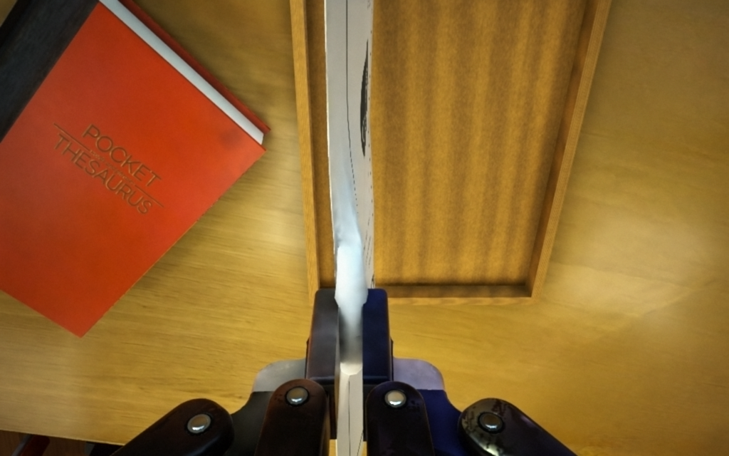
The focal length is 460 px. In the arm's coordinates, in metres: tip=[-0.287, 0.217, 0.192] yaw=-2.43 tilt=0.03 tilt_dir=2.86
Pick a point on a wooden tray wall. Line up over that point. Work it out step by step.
Wooden tray wall: at (584, 50)
Going straight down, the gripper lands at: (354, 114)
Error right in the picture ≈ 0.153 m
Error up in the picture ≈ 0.045 m
Picture right, in the arm's axes = (cos(yaw), sin(yaw)) = (cos(-2.43), sin(-2.43)) = (-0.757, -0.653)
Picture up, in the arm's axes = (-sin(yaw), cos(yaw)) = (0.653, -0.757)
Move = error right × picture right + error up × picture up = 0.153 × (-0.757, -0.653) + 0.045 × (0.653, -0.757) = (-0.086, -0.134) m
Target = tip + move = (-0.287, 0.217) + (-0.086, -0.134) = (-0.373, 0.083) m
Distance to move = √((-0.086)² + (-0.134)²) = 0.159 m
Lined up already (within 0.02 m)? 0.159 ≥ 0.02, so no
